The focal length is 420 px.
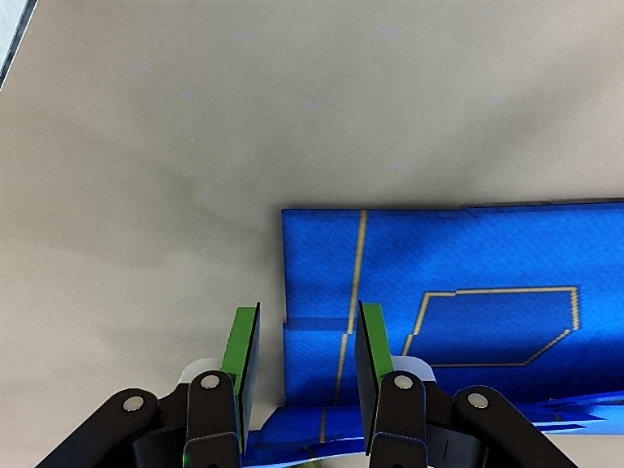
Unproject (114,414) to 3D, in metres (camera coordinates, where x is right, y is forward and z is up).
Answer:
(-0.049, 0.105, -0.045)

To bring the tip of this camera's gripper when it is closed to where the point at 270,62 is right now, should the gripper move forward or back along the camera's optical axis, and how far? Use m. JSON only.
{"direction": "back", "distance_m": 0.037}

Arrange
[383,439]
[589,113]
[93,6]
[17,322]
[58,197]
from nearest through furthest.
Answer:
[383,439] < [93,6] < [589,113] < [58,197] < [17,322]

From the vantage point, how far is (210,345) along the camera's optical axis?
22.3 centimetres

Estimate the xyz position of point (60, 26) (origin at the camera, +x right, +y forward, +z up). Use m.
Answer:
(-0.070, 0.117, 0.058)

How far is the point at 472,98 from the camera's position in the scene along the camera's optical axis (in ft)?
0.431

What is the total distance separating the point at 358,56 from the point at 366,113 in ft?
0.059

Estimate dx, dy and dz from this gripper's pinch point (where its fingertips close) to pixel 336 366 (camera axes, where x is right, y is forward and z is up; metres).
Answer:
(0.015, 0.066, -0.036)

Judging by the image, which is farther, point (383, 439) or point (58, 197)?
point (58, 197)

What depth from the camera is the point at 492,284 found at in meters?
0.183

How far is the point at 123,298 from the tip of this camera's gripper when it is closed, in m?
0.094

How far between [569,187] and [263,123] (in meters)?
0.113

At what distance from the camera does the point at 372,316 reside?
147mm

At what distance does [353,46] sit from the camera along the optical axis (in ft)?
0.397

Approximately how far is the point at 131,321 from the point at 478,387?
0.165 metres

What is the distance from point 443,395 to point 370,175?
75mm

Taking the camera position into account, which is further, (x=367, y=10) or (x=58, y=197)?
(x=58, y=197)

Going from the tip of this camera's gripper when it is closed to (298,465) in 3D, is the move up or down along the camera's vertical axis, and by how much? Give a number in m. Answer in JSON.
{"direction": "down", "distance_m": 0.141}

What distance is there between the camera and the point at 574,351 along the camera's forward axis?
0.714 ft

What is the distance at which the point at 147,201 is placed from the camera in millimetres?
158

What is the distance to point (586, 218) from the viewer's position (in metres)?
0.158

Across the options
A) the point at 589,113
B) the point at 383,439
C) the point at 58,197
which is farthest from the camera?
the point at 58,197

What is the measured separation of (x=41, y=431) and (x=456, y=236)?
308mm

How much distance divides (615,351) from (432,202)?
0.476ft

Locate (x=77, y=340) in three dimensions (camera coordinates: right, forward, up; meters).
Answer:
(-0.122, 0.219, -0.055)

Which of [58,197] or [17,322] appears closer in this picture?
[58,197]

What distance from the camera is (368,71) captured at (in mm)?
126
